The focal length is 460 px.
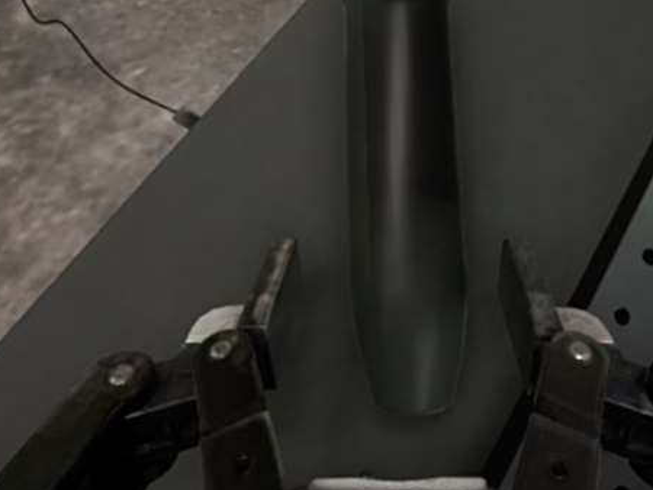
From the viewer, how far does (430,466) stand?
0.572 feet

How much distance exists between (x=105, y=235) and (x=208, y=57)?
0.916 m

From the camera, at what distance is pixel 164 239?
0.577 ft

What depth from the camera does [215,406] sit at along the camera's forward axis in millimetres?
100

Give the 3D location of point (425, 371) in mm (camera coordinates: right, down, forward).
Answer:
(31, 33, 139)

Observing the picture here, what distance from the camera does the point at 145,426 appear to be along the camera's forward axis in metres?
0.111

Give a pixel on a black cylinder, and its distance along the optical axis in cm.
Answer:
[417, 292], 13.6 cm

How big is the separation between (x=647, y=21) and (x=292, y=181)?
0.178m

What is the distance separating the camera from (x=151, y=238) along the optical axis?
0.577 feet

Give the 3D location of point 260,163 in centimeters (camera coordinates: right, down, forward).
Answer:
(-2.2, -3.5, 17.6)

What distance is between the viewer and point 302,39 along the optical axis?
0.577 ft

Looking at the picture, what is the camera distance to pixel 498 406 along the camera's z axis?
0.174 m

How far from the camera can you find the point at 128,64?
978 mm

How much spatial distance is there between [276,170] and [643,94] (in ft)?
0.533

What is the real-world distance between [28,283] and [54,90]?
14.78 inches
